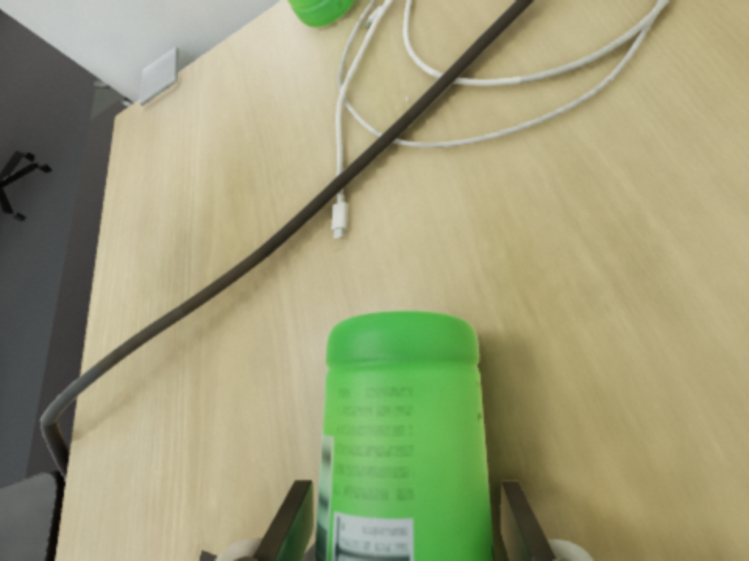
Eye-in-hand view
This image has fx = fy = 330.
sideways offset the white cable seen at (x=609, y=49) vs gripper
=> Right 11.5 cm.
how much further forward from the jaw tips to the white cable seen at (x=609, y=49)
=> 5.4 cm.
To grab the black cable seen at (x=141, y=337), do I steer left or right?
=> Left.
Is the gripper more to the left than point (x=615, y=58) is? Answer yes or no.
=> Yes.
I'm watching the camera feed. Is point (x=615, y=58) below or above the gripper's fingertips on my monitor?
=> Above.
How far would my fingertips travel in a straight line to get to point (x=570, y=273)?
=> 12.7 cm.
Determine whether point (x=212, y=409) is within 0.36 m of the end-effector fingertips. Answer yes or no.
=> Yes.
